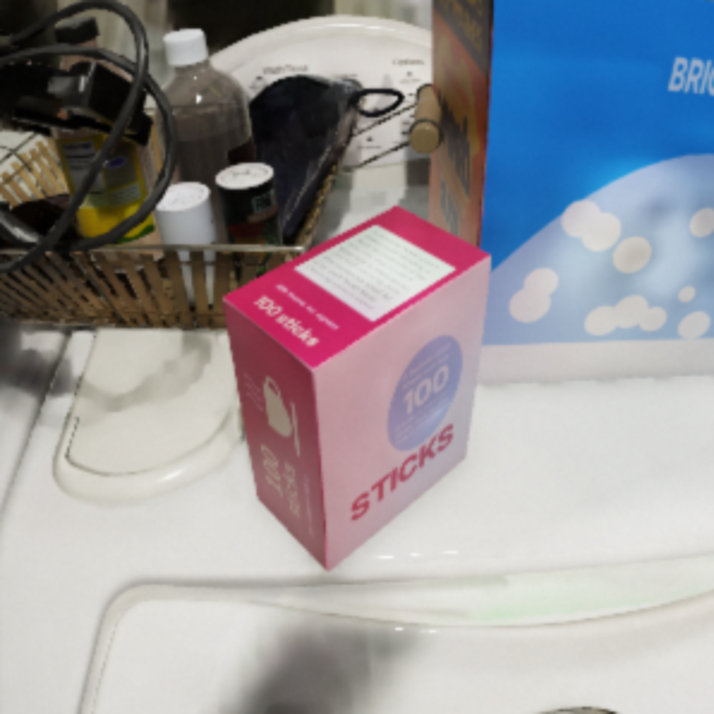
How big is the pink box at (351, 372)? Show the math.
Real size ~ 15.9 cm
Endpoints: (249, 457), (490, 259)
Size in the image = sqrt((490 - 249)**2 + (457 - 259)**2) = 312 px
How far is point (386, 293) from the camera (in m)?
0.299
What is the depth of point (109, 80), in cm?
34.3
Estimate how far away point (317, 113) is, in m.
0.559
